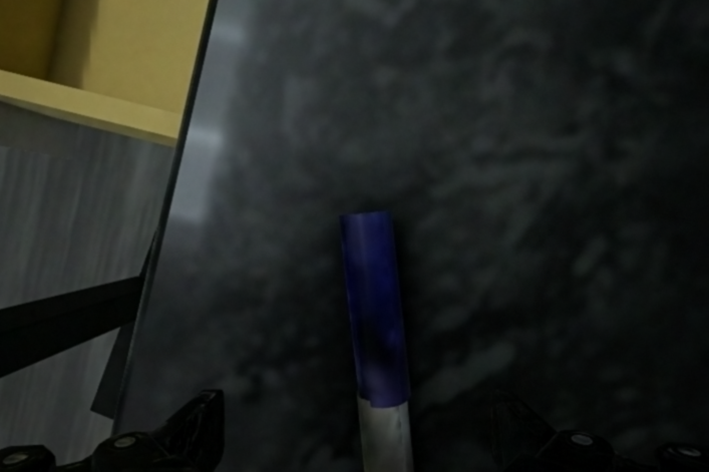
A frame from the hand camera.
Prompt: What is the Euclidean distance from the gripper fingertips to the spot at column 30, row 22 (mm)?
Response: About 334 mm

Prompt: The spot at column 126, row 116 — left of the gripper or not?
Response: Yes

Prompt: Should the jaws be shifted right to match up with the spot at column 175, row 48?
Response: No

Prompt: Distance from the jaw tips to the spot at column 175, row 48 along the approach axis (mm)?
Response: About 143 mm

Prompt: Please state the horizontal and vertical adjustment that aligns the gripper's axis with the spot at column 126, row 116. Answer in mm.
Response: 126 mm to the left, then 128 mm up

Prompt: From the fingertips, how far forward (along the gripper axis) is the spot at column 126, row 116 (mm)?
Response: About 67 mm

